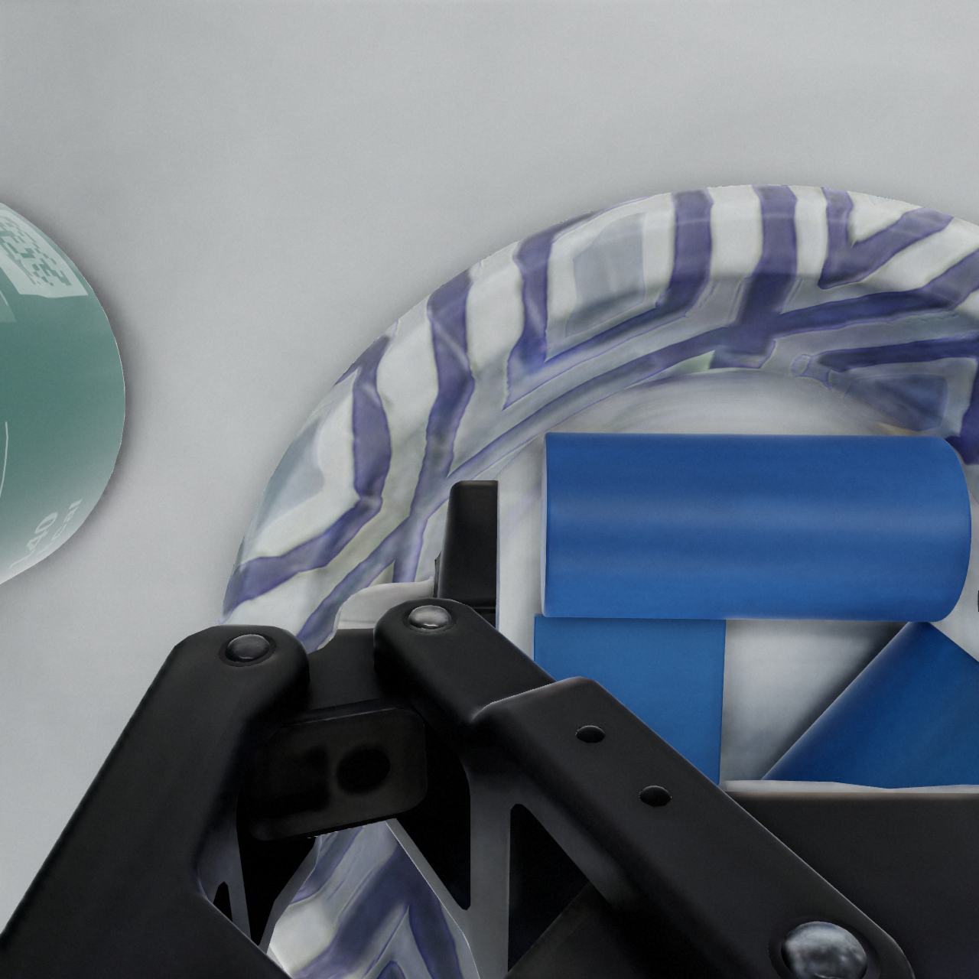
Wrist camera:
Q: How far are the pincers' tips from the spot at pixel column 11, row 173? Tell me briefly.
A: Around 12.8 cm, I'd say.
Q: What is the lateral distance, with direction, from the gripper tips to the spot at pixel column 56, row 14? Tell me briefly.
A: Something like 10.6 cm left.
Q: Required end-effector translation to the spot at pixel column 765, row 4? Reply in plain English.
A: 0.6 cm right, 7.1 cm up and 3.8 cm forward, relative to the hand.
